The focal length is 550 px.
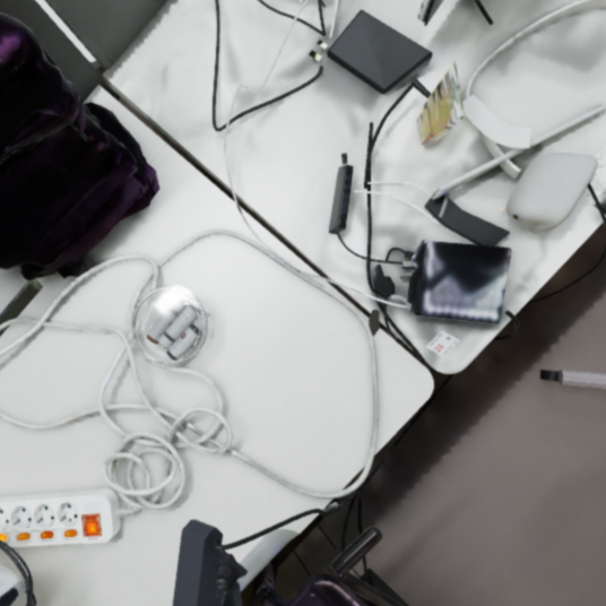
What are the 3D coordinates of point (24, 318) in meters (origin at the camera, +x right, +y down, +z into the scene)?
(-0.496, 0.027, 0.898)

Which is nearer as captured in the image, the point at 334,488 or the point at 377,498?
the point at 334,488

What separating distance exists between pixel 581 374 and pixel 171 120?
118.0 cm

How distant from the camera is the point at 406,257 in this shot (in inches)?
34.67

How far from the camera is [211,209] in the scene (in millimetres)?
905

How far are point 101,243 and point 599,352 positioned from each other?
132.4 cm

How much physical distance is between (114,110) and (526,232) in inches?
27.70

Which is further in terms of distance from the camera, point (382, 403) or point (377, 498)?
point (377, 498)

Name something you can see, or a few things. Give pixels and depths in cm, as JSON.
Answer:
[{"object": "black power brick", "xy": [392, 65], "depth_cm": 87.7}, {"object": "light grey rounded box", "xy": [547, 199], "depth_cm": 81.2}]

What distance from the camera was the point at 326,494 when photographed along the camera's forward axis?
2.887ft

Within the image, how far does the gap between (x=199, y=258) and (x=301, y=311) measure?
0.191 metres

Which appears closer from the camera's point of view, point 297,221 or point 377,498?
point 297,221

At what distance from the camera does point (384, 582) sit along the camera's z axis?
1582mm

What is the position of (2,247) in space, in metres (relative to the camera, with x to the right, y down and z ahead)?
(-0.434, -0.081, 0.720)

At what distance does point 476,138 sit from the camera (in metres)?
0.901

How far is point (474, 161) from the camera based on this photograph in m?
0.900

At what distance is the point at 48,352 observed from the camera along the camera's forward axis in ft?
2.960

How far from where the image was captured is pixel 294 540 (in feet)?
5.037
